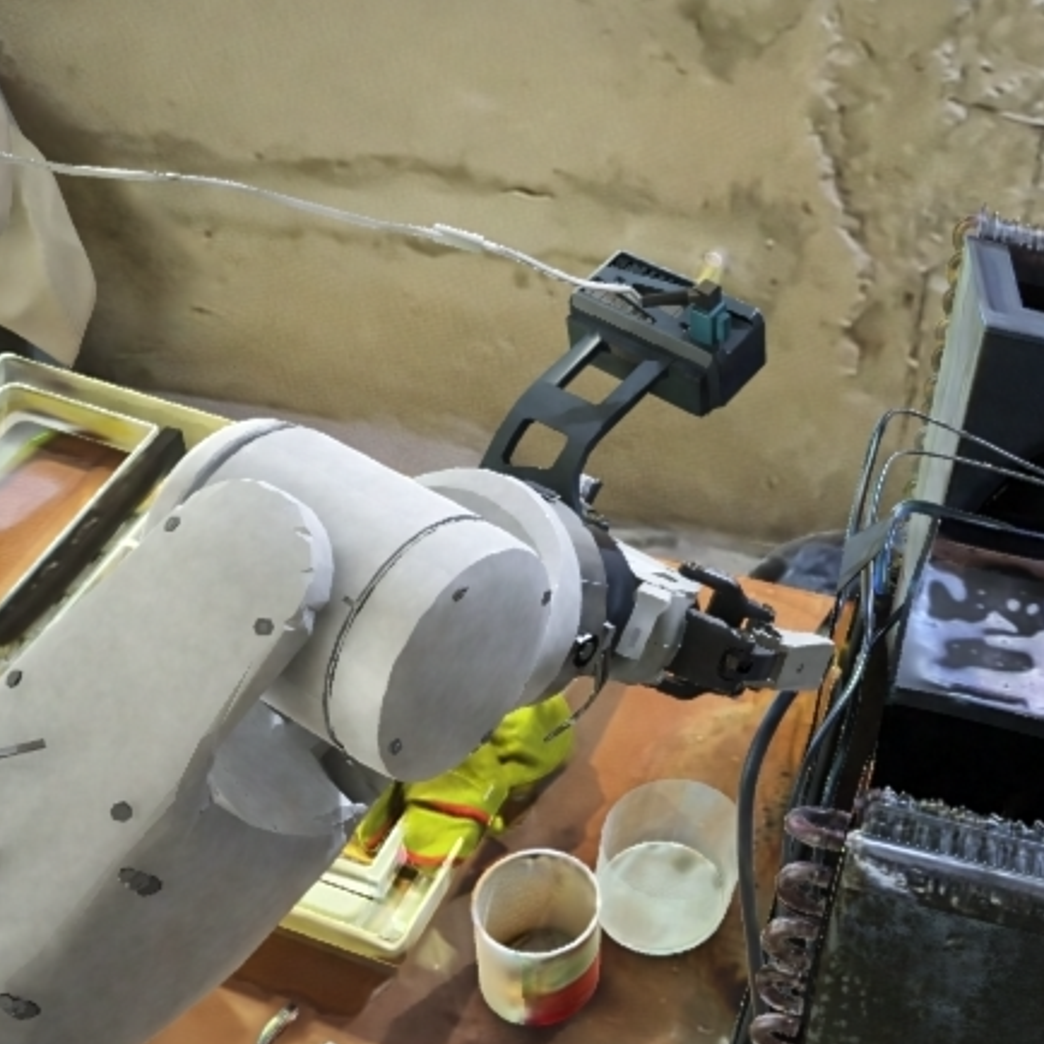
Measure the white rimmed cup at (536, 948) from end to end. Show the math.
Physical size ≈ 10.6 cm
Opposite edges: (536, 849), (536, 1024)
Apparent size = 1024 − 849 = 175 px
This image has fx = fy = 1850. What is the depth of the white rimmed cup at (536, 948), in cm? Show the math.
Distance = focal length × physical size ÷ apparent size = 1850 × 10.6 ÷ 175 = 112.1 cm
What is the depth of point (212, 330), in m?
2.376
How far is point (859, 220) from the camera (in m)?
2.044
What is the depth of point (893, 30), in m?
1.868
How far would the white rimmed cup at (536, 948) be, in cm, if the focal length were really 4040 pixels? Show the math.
Distance = focal length × physical size ÷ apparent size = 4040 × 10.6 ÷ 175 = 244.7 cm
